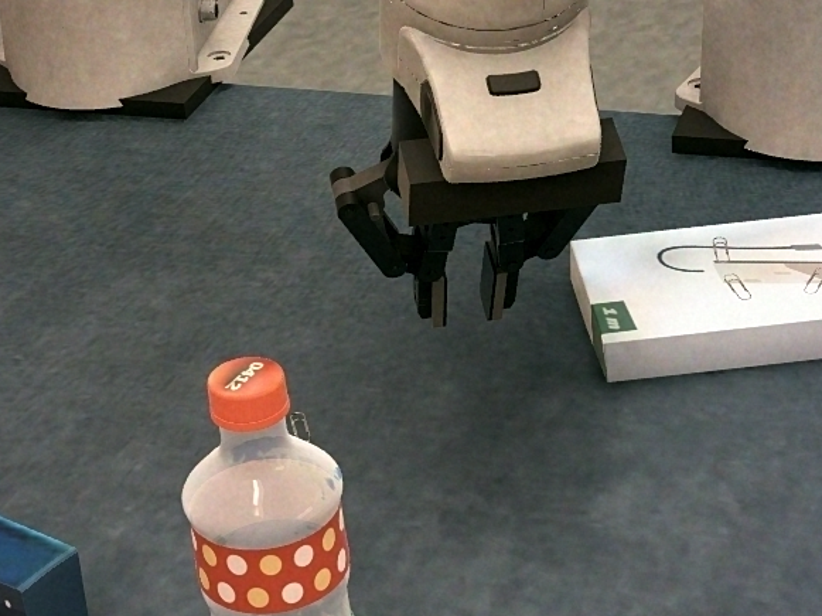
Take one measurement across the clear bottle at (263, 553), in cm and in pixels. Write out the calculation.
Physical size: about 6.0 cm
Edges: (195, 562), (347, 544)
Size in pixels = sqrt((347 - 195)^2 + (562 - 544)^2) = 153 px
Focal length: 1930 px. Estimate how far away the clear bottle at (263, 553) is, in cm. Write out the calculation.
Depth = focal length * physical size / size in pixels = 1930 * 6.0 / 153 = 75.7 cm
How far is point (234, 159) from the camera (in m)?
1.25
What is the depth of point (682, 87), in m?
1.23
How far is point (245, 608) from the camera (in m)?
0.75
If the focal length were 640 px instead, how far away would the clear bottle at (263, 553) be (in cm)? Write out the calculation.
Depth = focal length * physical size / size in pixels = 640 * 6.0 / 153 = 25.1 cm
